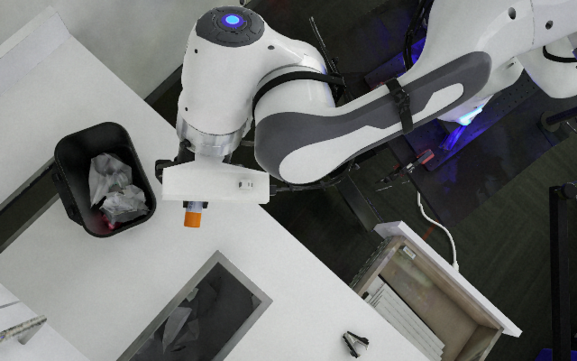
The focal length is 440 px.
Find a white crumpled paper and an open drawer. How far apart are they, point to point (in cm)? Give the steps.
White crumpled paper: at (124, 208), depth ~ 82.9 cm
Open drawer: at (429, 288), depth ~ 119.5 cm
Gap in the image plane ~ 73.5 cm
Depth gap = 119.5 - 82.9 = 36.6 cm
Straight-line distance = sqrt(gap in the image plane**2 + depth gap**2) = sqrt(73.5**2 + 36.6**2) = 82.1 cm
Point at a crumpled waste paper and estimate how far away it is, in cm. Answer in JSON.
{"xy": [113, 168], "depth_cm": 85.6}
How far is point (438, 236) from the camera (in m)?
1.992
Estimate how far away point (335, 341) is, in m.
0.967
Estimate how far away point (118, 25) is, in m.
1.123
